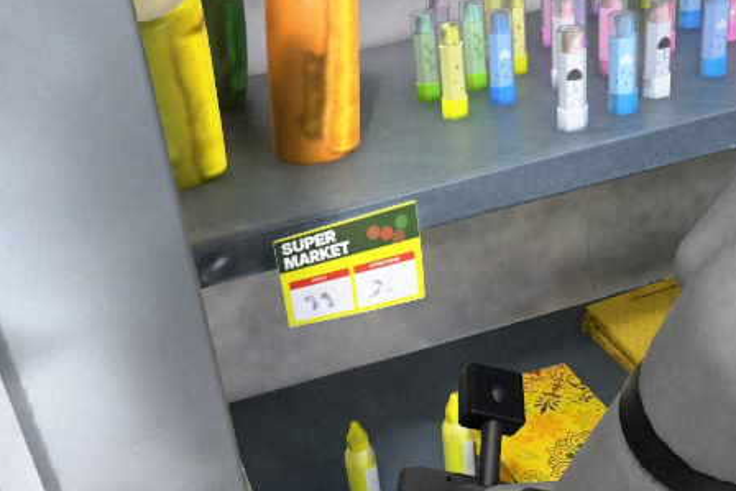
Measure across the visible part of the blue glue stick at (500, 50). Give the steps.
Physical size ≈ 7.7 cm
Edge pixels: (498, 8), (503, 104)
Apparent size = √((503 - 498)² + (104 - 8)²) = 96 px
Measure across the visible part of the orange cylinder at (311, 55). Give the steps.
Physical size ≈ 6.8 cm
Edge pixels: (266, 56), (358, 54)
Apparent size = √((358 - 266)² + (56 - 54)²) = 92 px
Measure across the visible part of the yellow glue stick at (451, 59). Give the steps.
Physical size ≈ 7.8 cm
Edge pixels: (448, 20), (456, 119)
Apparent size = √((456 - 448)² + (119 - 20)²) = 99 px
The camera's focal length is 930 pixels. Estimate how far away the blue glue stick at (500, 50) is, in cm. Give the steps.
Depth = focal length · physical size / apparent size = 930 · 7.7 / 96 = 74.6 cm
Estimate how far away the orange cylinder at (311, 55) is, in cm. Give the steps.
Depth = focal length · physical size / apparent size = 930 · 6.8 / 92 = 68.7 cm
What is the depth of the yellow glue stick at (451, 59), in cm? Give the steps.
Depth = focal length · physical size / apparent size = 930 · 7.8 / 99 = 73.3 cm
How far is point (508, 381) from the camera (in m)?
0.633
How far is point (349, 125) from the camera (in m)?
0.712
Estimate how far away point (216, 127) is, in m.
0.698
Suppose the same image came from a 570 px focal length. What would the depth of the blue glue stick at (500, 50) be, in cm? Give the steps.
Depth = focal length · physical size / apparent size = 570 · 7.7 / 96 = 45.7 cm
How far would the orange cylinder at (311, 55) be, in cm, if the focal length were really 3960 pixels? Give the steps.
Depth = focal length · physical size / apparent size = 3960 · 6.8 / 92 = 292.7 cm
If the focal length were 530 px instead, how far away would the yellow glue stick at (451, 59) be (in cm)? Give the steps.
Depth = focal length · physical size / apparent size = 530 · 7.8 / 99 = 41.8 cm
